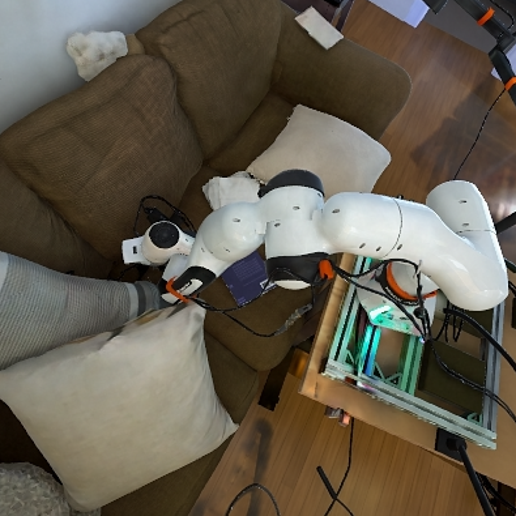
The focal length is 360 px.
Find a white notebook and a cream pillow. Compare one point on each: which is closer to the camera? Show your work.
White notebook: pixel (325, 39), depth ≈ 147.9 cm
Cream pillow: pixel (103, 413), depth ≈ 75.4 cm
Depths: 75.4 < 147.9
Answer: cream pillow
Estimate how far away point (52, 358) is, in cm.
75.5
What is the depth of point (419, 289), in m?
0.586
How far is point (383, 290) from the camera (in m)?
0.879
